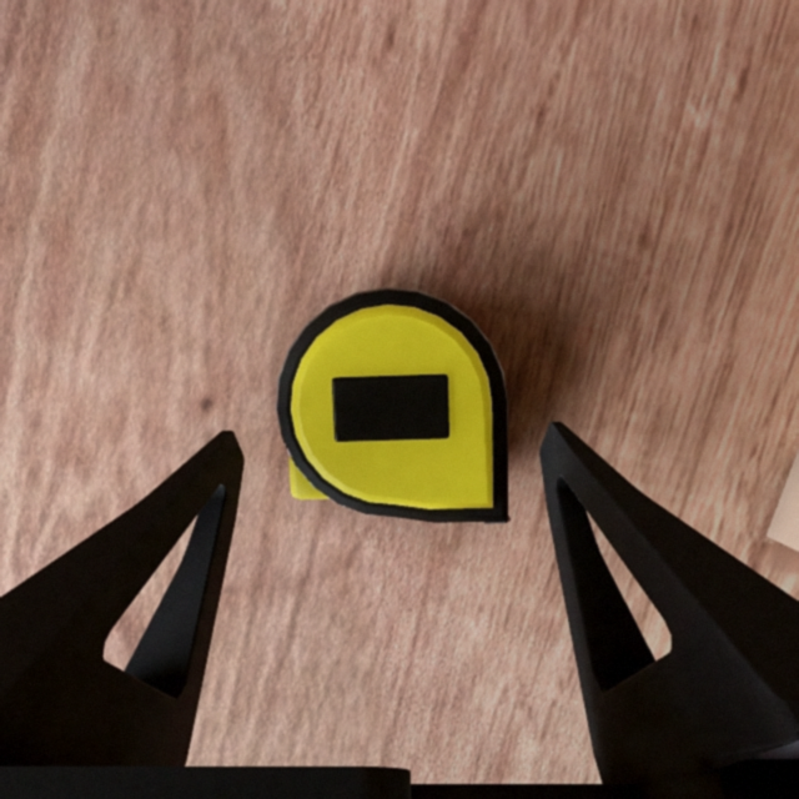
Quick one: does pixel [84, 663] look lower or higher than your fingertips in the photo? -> lower
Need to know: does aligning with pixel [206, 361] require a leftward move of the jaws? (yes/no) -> yes
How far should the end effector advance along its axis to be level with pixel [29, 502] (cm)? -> about 0.5 cm
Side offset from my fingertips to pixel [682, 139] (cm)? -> right: 9.9 cm
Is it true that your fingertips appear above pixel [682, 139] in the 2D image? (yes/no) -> no
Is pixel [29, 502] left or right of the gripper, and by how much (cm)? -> left: 13.5 cm
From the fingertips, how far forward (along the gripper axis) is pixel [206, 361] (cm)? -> about 3.8 cm
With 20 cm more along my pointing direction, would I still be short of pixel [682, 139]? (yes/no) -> no
